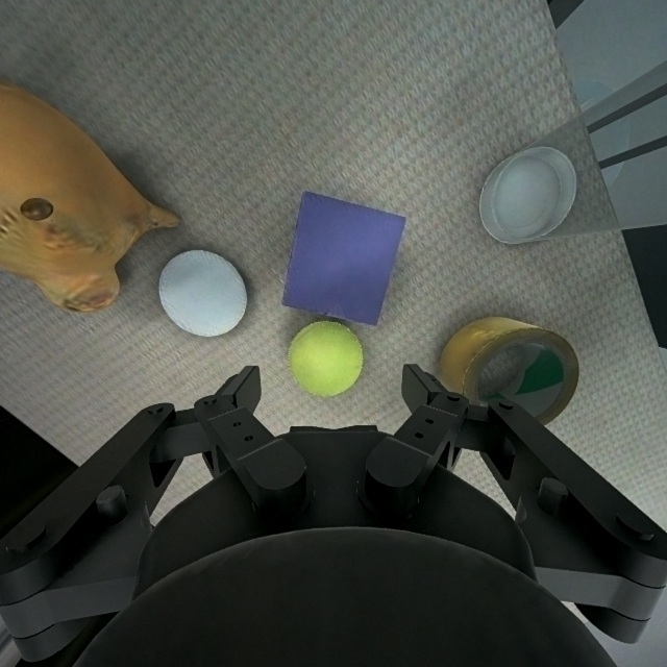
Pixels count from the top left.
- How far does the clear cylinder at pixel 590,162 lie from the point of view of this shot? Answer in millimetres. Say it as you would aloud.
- one hundred twenty-seven millimetres
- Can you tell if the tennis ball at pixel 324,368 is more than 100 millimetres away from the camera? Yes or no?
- yes
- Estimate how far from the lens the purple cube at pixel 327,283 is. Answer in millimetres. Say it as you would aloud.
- one hundred sixty-eight millimetres
